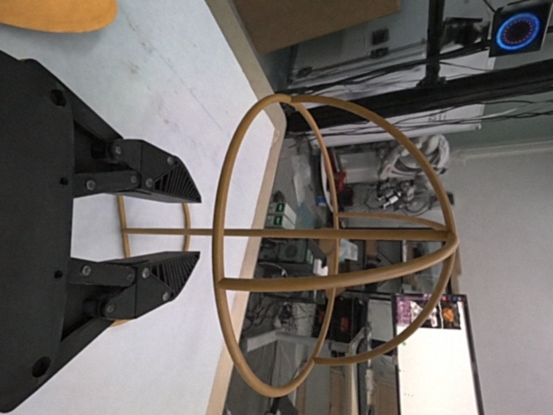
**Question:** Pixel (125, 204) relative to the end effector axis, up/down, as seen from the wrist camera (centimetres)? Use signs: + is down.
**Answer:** -2.6

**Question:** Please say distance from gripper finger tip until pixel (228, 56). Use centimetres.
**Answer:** 32.5

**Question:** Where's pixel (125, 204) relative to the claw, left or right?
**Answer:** left

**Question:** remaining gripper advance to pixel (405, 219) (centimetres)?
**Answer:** 0.6

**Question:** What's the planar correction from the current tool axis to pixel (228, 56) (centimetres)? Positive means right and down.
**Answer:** -3.0, -26.3

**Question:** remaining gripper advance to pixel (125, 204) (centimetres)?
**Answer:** 3.9

